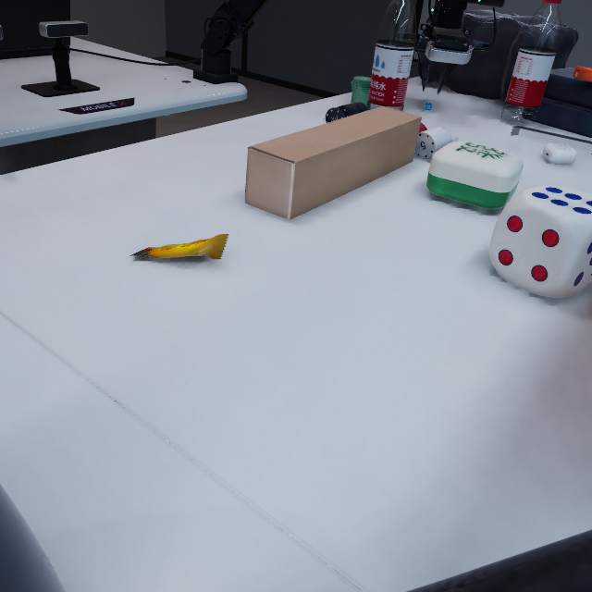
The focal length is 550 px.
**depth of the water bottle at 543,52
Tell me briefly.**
The depth is 0.961 m.

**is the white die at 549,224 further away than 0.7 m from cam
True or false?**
False.

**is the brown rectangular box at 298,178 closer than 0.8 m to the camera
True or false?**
True.

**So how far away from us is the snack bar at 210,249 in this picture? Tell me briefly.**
The snack bar at 210,249 sits about 0.509 m away.

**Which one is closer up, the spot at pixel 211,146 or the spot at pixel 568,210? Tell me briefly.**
The spot at pixel 568,210, by the look of it.

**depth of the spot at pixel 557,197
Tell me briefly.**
It's 0.505 m away.

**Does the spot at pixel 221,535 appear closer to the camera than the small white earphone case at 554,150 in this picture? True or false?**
True.

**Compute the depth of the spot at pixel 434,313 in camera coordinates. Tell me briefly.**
0.475 m, roughly.

